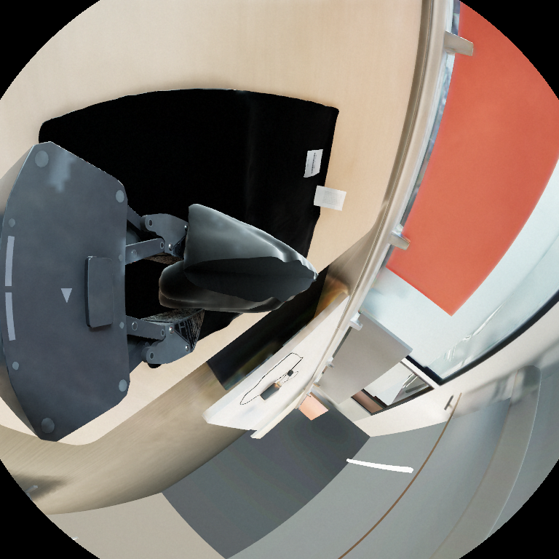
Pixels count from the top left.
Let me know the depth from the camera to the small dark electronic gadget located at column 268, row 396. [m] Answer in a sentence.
The estimated depth of the small dark electronic gadget located at column 268, row 396 from the camera is 0.812 m.

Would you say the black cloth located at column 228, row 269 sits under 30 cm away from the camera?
Yes.

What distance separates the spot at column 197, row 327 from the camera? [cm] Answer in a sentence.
Looking through the camera, the spot at column 197, row 327 is about 16.4 cm away.

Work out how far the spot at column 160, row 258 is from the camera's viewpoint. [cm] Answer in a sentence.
The estimated depth of the spot at column 160, row 258 from the camera is 13.7 cm.

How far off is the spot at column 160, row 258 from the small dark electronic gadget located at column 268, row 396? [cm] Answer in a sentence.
From the small dark electronic gadget located at column 268, row 396 to the spot at column 160, row 258 it is 82.2 cm.

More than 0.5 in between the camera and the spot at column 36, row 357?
Yes.

